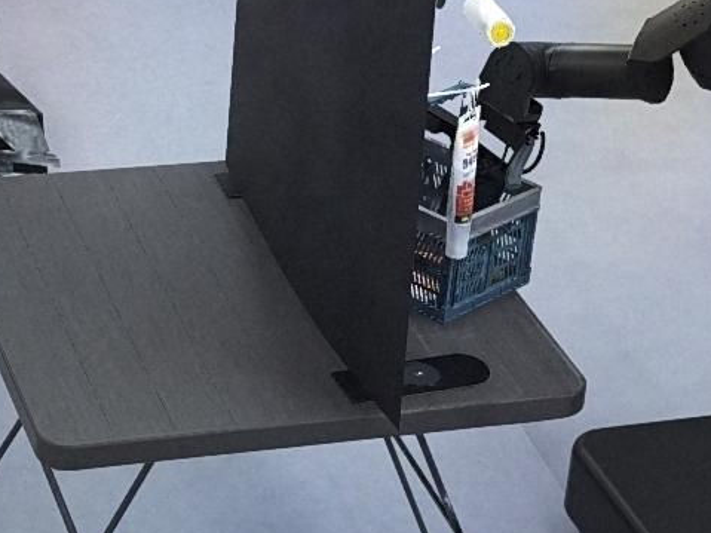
Prompt: Work out how far the white paint roller near (499, 31) is from the camera's viewpoint. Round it.
Response: Approximately 3.3 metres

Prompt: i need the depth for the spot at pixel (457, 172)
Round it.
Response: Approximately 3.5 metres

Prompt: What is the distance between the camera and the spot at pixel (204, 244)? Round it.
Response: Approximately 3.9 metres

Prompt: Which of these is closer to the viewer: the spot at pixel (434, 168) or the spot at pixel (408, 100)?
Response: The spot at pixel (408, 100)

Prompt: What is the distance between the camera and the spot at pixel (162, 331)? Round it.
Response: Approximately 3.6 metres

Prompt: Work out how far the spot at pixel (523, 308) is from the camera's viewpoint. Round it.
Response: Approximately 3.8 metres

Prompt: Calculate the distance from the spot at pixel (204, 244) to the white paint roller near (499, 31). Round it.
Response: Approximately 0.7 metres

